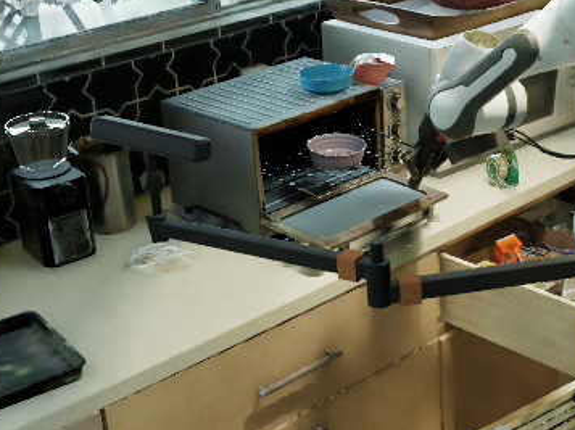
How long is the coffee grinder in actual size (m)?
0.30

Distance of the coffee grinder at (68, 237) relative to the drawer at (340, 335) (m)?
0.56

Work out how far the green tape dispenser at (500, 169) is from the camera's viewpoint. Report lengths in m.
2.50

